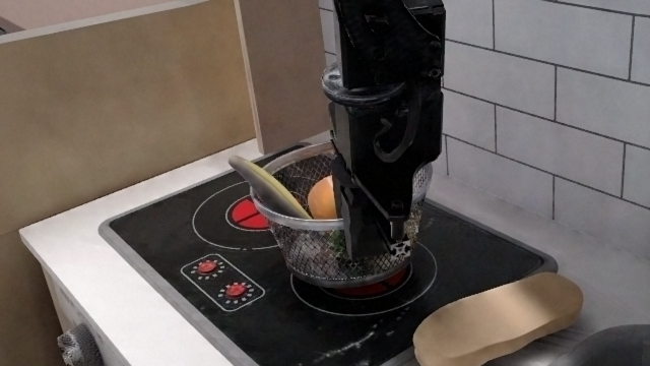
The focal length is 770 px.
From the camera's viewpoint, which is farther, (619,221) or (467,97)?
(467,97)

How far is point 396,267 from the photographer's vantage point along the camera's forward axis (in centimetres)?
44.6

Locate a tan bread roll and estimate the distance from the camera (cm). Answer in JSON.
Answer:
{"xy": [510, 329], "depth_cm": 38.9}

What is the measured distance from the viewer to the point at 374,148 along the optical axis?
36.6cm

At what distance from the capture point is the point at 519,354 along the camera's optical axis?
15.83 inches

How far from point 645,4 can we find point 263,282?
0.886ft

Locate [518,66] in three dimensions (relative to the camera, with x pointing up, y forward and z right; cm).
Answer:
(7.4, 49.0, 12.3)

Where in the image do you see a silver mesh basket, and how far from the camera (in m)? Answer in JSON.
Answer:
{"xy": [319, 270], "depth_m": 0.459}

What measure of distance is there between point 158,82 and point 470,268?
0.999 ft

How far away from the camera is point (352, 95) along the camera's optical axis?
0.344 metres

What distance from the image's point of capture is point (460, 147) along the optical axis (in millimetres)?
565

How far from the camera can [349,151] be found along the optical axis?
0.367 metres

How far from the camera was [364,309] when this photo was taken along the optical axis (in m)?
0.444

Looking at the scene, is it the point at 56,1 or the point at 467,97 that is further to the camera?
the point at 56,1

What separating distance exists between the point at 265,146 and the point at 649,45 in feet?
1.105

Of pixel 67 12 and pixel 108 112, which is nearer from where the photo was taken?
pixel 108 112

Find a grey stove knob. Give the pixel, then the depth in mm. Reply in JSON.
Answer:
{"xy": [80, 350], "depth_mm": 530}

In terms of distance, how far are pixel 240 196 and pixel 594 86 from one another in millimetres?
271

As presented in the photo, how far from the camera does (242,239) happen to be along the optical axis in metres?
0.531

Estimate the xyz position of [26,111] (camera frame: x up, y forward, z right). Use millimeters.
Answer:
(53, 569, -221)
